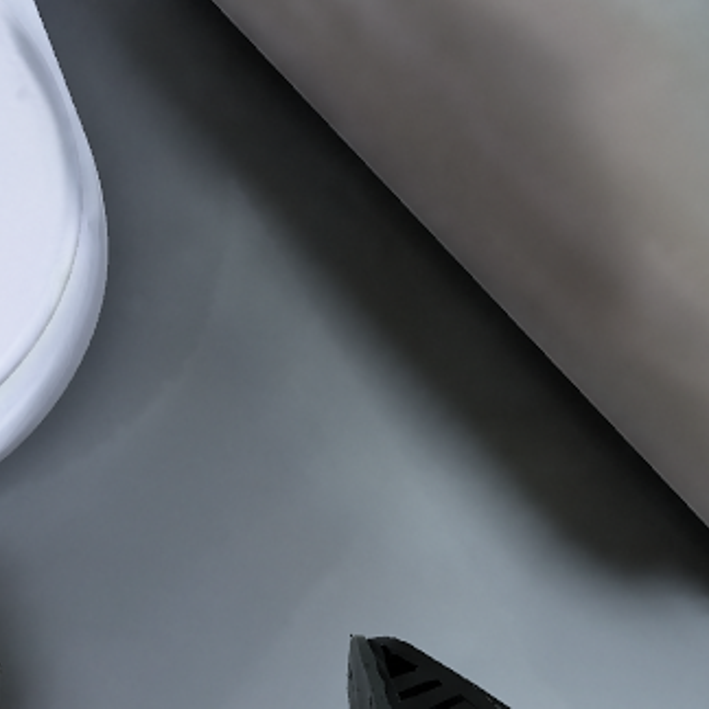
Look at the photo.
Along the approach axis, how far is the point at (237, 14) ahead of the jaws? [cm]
24.2
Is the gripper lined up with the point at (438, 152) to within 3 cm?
No
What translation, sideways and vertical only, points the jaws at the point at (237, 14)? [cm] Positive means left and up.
(-1.0, 3.1)
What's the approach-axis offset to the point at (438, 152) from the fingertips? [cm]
17.5
